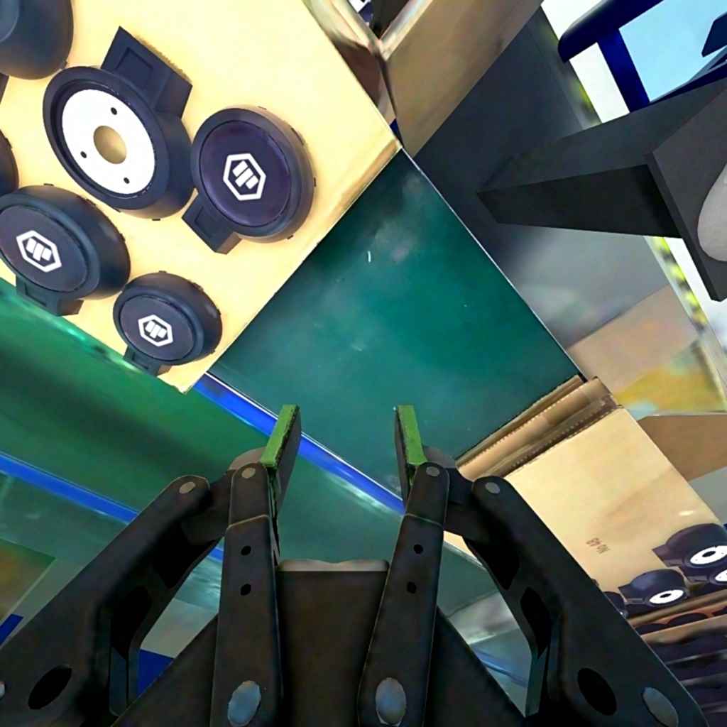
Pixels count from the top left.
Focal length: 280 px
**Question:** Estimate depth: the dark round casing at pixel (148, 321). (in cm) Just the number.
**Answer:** 25.6

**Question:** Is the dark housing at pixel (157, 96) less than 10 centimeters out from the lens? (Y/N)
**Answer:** N.

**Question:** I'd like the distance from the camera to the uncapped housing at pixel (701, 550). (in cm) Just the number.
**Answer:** 47.0

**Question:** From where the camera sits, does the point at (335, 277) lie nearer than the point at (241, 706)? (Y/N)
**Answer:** N.

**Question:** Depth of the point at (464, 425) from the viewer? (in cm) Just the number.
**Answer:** 49.6

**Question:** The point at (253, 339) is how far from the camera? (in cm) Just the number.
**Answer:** 41.6

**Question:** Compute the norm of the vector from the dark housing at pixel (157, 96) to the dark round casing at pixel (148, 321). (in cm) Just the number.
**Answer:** 16.8

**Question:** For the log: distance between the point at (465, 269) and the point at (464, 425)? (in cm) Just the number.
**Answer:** 27.0

